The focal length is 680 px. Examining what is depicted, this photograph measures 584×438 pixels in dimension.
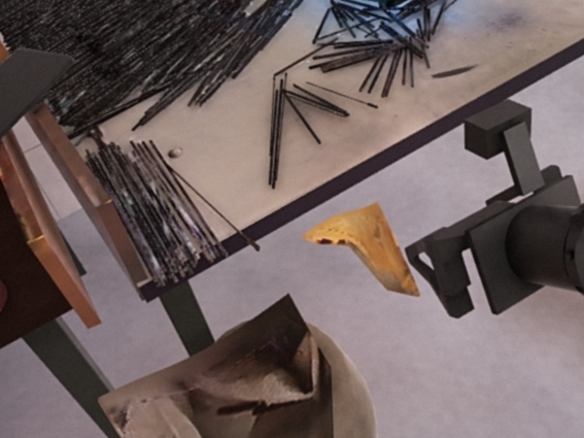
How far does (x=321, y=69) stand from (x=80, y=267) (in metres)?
0.99

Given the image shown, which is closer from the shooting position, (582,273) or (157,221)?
(582,273)

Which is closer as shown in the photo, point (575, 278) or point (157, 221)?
point (575, 278)

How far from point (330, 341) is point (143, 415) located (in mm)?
252

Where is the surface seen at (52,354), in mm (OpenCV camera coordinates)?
(-275, 154, 785)

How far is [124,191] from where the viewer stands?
74.5 cm

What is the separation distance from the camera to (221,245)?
0.70m

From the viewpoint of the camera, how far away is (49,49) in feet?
3.11

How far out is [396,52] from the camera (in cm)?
84.5

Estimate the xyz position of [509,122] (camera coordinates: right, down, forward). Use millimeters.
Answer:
(150, -67, 475)

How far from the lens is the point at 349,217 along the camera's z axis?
76.2 cm

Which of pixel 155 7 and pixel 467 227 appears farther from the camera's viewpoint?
pixel 155 7

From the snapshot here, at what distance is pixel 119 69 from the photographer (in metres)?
0.89

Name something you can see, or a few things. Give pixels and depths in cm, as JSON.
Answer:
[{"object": "black mobile phone", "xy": [18, 87], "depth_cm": 70.3}, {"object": "black rod", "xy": [273, 170], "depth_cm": 74.9}]

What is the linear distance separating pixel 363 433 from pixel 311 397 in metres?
0.15

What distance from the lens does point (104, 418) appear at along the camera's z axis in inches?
36.52

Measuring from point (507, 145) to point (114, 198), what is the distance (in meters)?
0.43

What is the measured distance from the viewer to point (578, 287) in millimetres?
449
